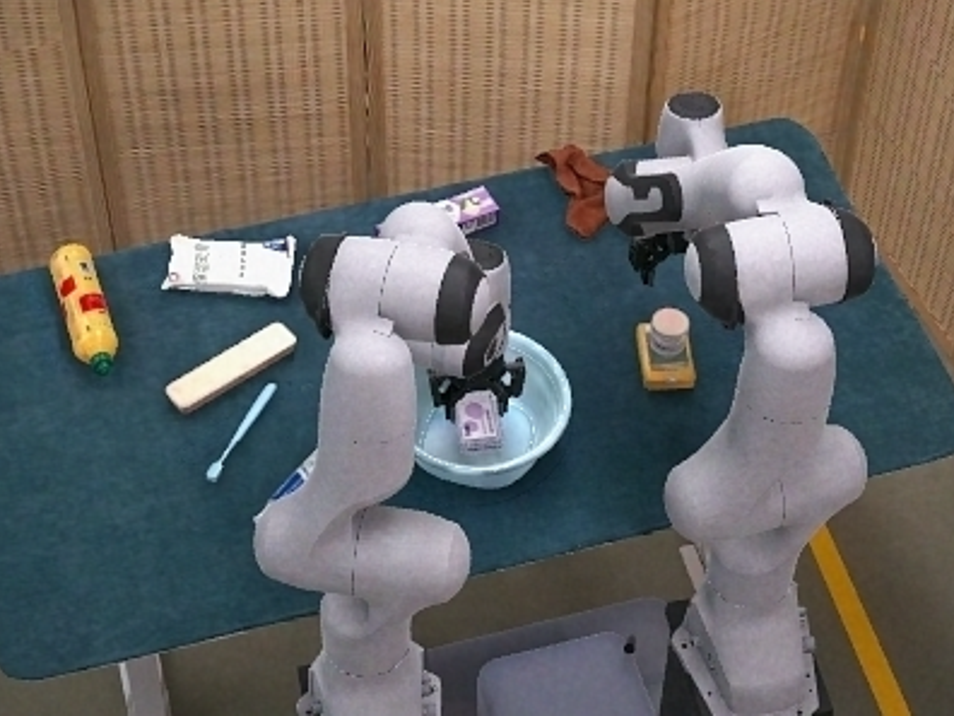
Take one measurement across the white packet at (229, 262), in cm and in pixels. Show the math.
Physical size ≈ 18.4 cm
Edges: (171, 258), (290, 268)
Size in the image = sqrt((290 - 171)^2 + (268 - 258)^2) = 119 px
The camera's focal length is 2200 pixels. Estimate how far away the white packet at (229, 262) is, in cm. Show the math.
Depth = focal length * physical size / size in the image = 2200 * 18.4 / 119 = 340.2 cm
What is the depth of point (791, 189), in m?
2.52
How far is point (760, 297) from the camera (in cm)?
245.7
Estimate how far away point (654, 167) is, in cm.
284.2
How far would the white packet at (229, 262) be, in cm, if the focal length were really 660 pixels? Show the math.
Depth = focal length * physical size / size in the image = 660 * 18.4 / 119 = 102.1 cm
